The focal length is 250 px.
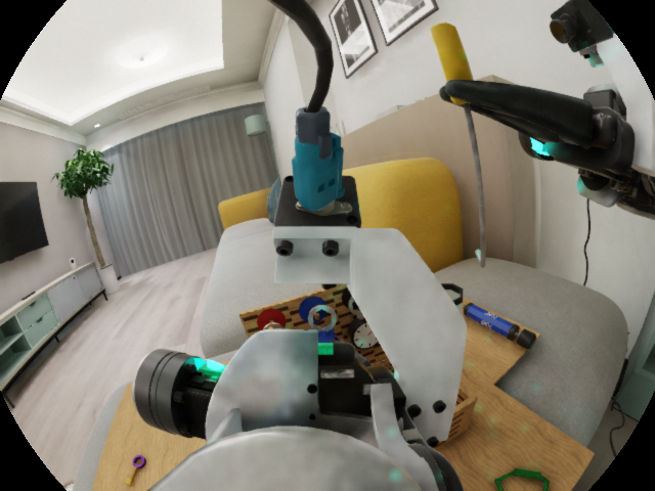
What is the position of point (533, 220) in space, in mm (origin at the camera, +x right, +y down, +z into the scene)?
(677, -82, 609)

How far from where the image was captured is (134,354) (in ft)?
3.360

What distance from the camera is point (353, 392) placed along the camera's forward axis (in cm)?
7.5

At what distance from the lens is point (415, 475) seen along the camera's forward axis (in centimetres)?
3.1

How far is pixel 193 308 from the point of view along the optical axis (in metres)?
1.540

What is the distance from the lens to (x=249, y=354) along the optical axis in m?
0.074

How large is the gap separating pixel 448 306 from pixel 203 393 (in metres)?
0.098

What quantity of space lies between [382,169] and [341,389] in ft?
2.203

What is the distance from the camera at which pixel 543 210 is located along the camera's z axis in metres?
0.629

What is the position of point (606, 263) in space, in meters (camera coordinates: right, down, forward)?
(0.885, 0.057, 0.416)

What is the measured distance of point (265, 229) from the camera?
1.813 m

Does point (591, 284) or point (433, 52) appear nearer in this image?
point (591, 284)

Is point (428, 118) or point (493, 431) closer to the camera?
point (493, 431)

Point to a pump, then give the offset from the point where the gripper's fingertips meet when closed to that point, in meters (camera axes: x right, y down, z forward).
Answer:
(475,313), offset (0.239, 0.036, 0.147)

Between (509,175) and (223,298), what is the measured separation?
92.7 centimetres

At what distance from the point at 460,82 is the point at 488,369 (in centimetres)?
31.9

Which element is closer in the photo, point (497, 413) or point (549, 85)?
point (497, 413)

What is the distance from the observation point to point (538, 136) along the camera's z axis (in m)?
0.098
